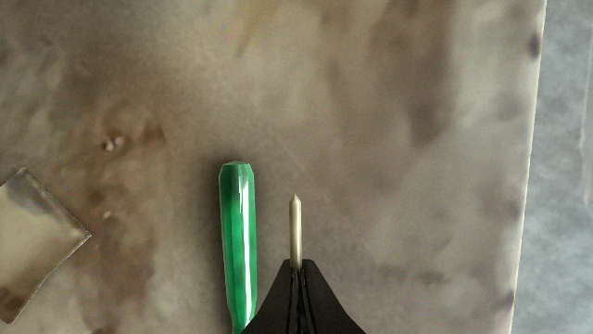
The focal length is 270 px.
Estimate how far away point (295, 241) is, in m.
0.086
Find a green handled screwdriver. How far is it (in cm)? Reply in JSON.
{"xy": [245, 232], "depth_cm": 13.7}
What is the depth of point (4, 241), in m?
0.159
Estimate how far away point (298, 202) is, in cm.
8.6
